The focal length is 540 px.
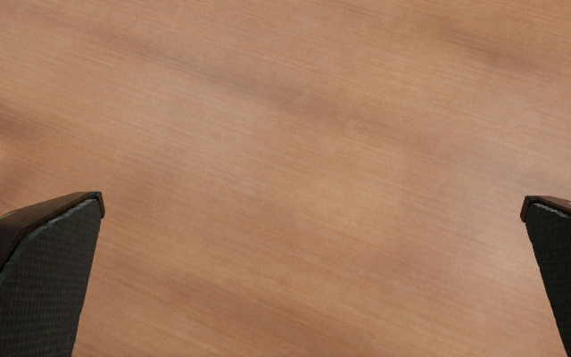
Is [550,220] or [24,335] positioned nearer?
[24,335]

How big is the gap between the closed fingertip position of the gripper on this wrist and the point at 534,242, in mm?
42

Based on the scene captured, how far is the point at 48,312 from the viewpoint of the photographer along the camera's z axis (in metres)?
0.082

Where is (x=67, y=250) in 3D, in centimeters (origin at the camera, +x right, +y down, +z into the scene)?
(-3.6, 1.2, 8.9)

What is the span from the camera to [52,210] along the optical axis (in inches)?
3.46

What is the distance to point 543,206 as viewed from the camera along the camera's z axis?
100 mm

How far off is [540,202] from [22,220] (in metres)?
0.091

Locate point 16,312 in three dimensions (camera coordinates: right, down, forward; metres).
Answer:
(-0.036, 0.018, 0.072)

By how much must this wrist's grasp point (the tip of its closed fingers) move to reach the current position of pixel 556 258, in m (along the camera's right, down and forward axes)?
(0.041, 0.008, -0.014)

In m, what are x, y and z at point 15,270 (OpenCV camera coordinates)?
(-0.036, 0.012, 0.071)

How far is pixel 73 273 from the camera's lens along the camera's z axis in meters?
0.091

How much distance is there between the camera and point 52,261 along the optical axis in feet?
0.272

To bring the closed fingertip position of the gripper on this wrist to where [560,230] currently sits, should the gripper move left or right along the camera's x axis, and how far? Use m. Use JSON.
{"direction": "right", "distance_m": 0.041}

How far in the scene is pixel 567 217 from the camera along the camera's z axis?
0.091m

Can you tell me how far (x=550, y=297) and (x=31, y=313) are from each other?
0.086m

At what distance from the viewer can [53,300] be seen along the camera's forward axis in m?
0.083

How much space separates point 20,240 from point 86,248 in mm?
23

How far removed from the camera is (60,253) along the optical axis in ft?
0.281

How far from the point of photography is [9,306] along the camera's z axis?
0.228ft

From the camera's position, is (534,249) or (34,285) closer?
(34,285)
